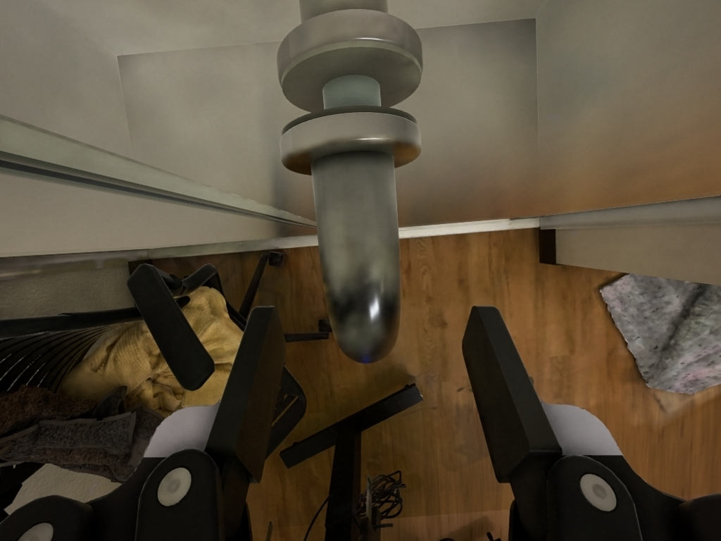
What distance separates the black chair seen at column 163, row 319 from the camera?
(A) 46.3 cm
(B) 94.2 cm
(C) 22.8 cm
A
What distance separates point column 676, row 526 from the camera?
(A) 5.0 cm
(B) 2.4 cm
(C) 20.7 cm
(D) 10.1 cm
A
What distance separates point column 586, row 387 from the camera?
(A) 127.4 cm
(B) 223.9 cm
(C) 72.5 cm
A
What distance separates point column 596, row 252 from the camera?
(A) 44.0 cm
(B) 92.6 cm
B
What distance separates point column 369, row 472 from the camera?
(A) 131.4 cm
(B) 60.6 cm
A
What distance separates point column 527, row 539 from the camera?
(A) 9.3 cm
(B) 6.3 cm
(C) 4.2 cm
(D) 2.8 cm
B
